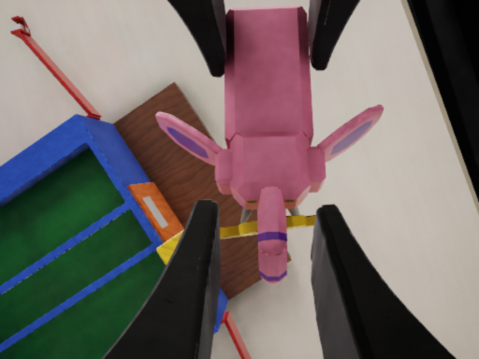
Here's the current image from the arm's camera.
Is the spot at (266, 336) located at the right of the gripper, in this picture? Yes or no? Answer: Yes
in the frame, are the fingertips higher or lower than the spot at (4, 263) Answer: Higher
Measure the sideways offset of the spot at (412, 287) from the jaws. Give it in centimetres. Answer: 10.6 centimetres right
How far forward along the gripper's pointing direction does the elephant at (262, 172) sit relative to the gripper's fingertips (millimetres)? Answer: 28 millimetres
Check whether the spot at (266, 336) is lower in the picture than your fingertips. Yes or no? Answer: Yes
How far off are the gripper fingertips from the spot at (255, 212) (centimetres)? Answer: 16.6 centimetres
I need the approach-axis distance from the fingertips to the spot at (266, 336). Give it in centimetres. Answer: 7.3 centimetres
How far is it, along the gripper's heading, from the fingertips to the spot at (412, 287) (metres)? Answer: 0.091 metres
